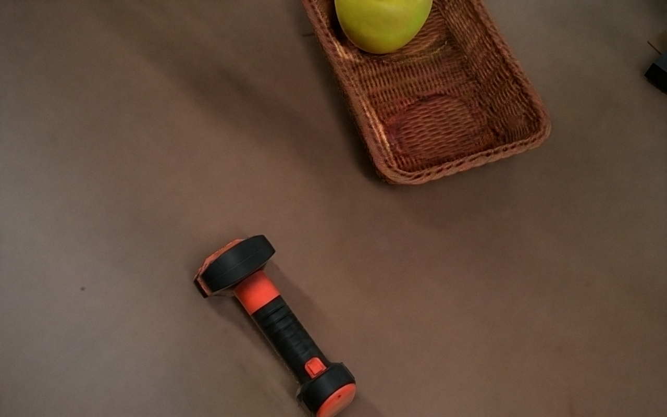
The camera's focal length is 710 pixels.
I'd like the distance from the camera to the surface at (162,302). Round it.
69 cm.
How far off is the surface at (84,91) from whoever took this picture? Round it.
79 cm.
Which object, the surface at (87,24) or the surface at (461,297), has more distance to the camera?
The surface at (87,24).
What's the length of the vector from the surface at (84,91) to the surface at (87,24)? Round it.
10 cm.
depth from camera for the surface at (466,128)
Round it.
80 cm.
